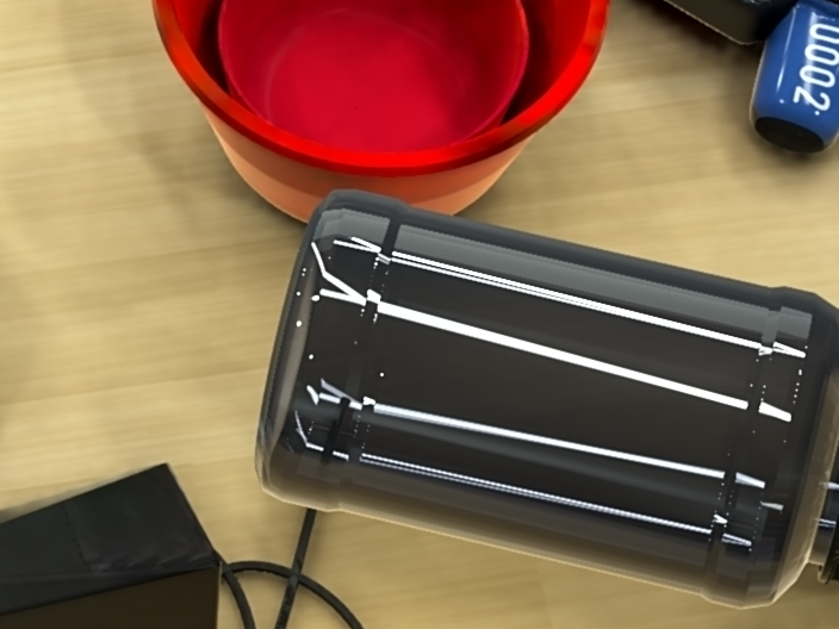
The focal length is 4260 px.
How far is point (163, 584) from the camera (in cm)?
128.0
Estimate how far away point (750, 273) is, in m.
1.400
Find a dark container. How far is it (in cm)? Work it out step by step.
Position in the image: (442, 312)
Edges: (527, 553), (596, 247)
Apparent size = sqrt((596 - 527)**2 + (553 - 247)**2) = 314 px
Actual size ~ 9.6 cm
Depth = focal length * actual size / apparent size = 4260 * 9.6 / 314 = 130.2 cm
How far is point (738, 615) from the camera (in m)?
1.336
